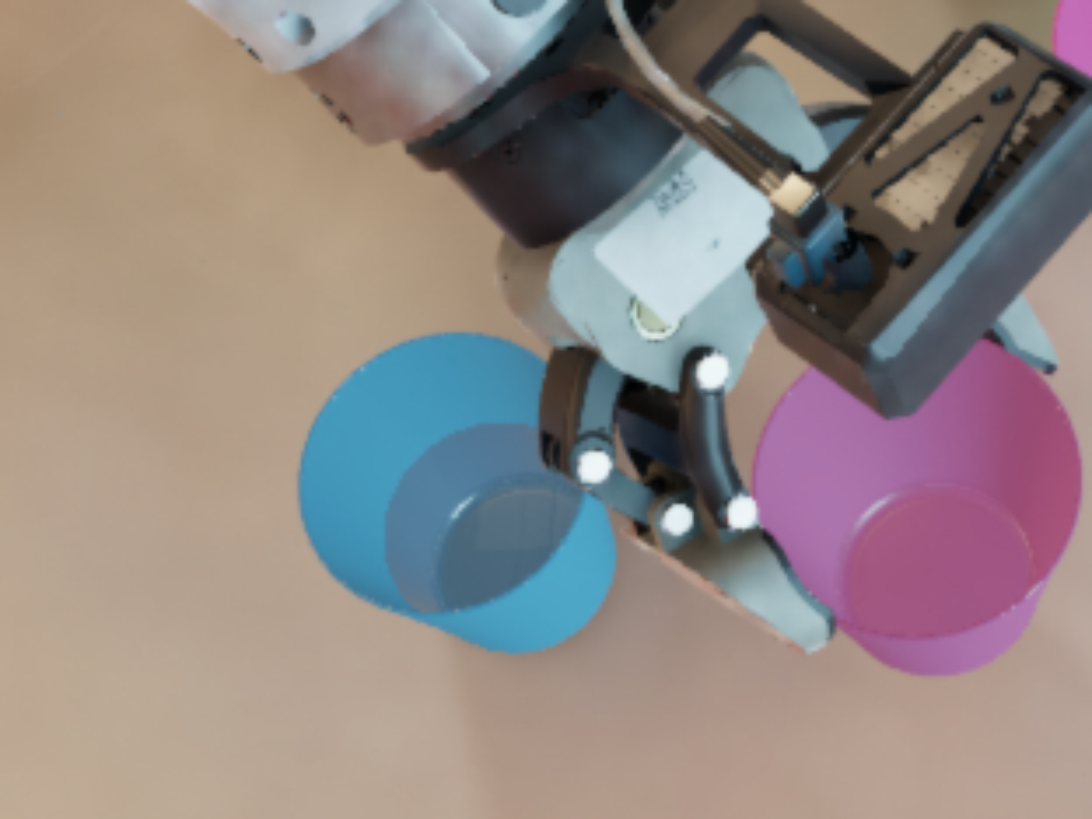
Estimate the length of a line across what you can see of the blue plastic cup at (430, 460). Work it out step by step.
Actual size ≈ 9.4 cm
Edge pixels: (384, 350), (511, 654)
Apparent size = √((511 - 384)² + (654 - 350)²) = 329 px
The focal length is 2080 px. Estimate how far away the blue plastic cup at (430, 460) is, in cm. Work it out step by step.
Depth = focal length × actual size / apparent size = 2080 × 9.4 / 329 = 59.4 cm
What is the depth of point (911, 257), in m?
0.363
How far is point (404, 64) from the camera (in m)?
0.401
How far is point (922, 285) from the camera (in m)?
0.359
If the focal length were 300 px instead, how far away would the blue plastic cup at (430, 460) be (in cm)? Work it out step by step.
Depth = focal length × actual size / apparent size = 300 × 9.4 / 329 = 8.6 cm
